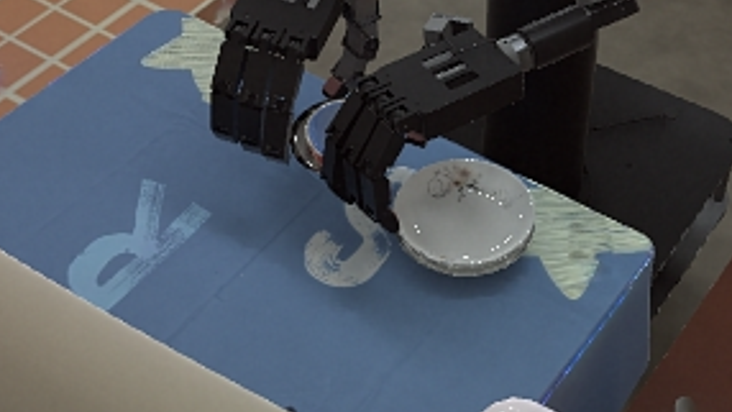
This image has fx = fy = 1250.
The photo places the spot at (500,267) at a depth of 1.48m.
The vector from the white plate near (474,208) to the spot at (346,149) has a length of 0.22m.
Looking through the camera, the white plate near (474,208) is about 1.55m away.
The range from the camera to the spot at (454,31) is 1.47m.
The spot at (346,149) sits 1.41m from the camera.
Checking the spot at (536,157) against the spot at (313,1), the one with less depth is the spot at (313,1).
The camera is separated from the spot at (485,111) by 1.39m.
